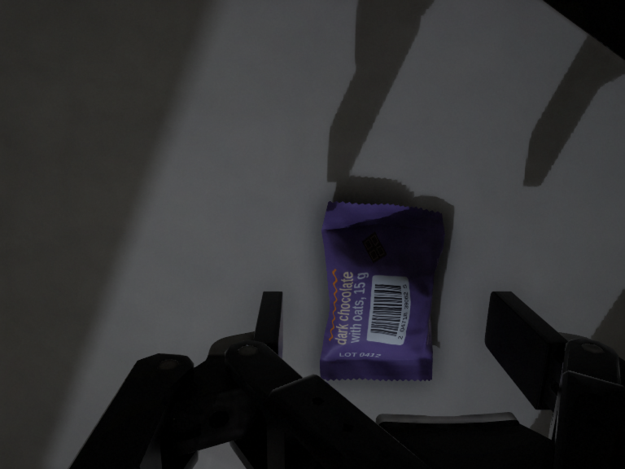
Looking at this photo, what's the depth of the spot at (x=477, y=168), in cm? Answer in JSON.
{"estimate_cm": 18.0}
Give me the range from the camera to the spot at (x=543, y=160). Answer in cm. Answer in JSON.
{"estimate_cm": 18.0}
How far is the spot at (x=104, y=314) from me, looking through this camera, in cm? Answer in JSON.
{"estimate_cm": 19.2}
